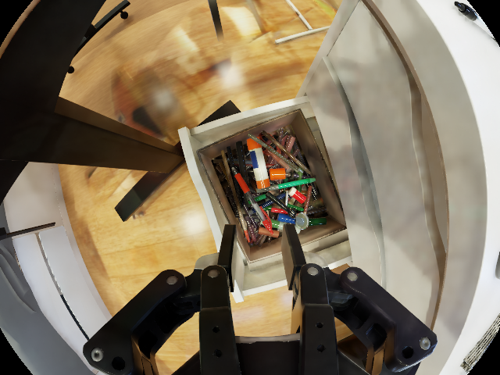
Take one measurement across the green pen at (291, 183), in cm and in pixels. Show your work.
Actual size ≈ 11.8 cm
Edges: (256, 191), (315, 179)
Apparent size = √((315 − 256)² + (191 − 179)²) = 60 px
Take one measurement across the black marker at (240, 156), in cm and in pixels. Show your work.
Actual size ≈ 7.7 cm
Edges: (238, 141), (244, 181)
Apparent size = √((244 − 238)² + (181 − 141)²) = 40 px
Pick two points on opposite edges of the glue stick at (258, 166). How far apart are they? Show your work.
Actual size ≈ 8.9 cm
Edges: (252, 139), (264, 188)
Apparent size = √((264 − 252)² + (188 − 139)²) = 50 px
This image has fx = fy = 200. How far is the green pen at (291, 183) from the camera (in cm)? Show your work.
Distance from the camera = focal length × actual size / apparent size = 200 × 11.8 / 60 = 39.3 cm
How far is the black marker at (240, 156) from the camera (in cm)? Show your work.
Distance from the camera = focal length × actual size / apparent size = 200 × 7.7 / 40 = 38.5 cm
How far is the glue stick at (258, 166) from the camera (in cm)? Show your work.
Distance from the camera = focal length × actual size / apparent size = 200 × 8.9 / 50 = 35.6 cm
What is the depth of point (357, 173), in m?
0.221
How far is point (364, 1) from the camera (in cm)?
9.1
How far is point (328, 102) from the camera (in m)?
0.232
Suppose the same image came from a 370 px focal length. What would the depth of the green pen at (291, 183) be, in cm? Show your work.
Distance from the camera = focal length × actual size / apparent size = 370 × 11.8 / 60 = 72.8 cm
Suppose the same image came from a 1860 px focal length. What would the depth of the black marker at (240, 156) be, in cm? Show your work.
Distance from the camera = focal length × actual size / apparent size = 1860 × 7.7 / 40 = 358.1 cm
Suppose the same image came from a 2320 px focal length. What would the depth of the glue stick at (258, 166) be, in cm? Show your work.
Distance from the camera = focal length × actual size / apparent size = 2320 × 8.9 / 50 = 413.0 cm
